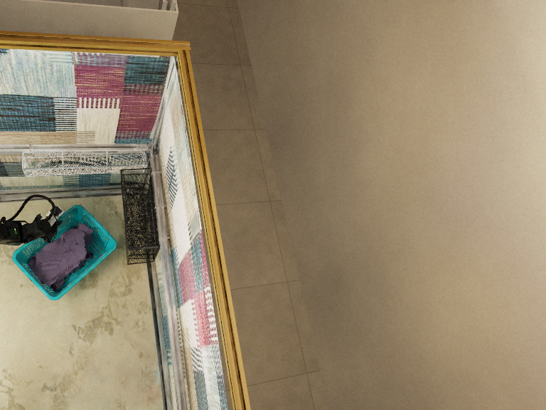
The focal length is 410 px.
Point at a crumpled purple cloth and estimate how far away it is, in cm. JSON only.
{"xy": [47, 270], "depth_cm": 170.6}
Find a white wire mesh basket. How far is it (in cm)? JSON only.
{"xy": [25, 168], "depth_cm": 151.5}
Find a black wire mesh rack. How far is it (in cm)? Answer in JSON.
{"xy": [156, 250], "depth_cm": 169.2}
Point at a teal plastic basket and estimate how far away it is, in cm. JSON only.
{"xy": [111, 243], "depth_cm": 177.6}
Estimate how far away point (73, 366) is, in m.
1.65
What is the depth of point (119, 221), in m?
1.91
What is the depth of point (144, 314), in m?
1.80
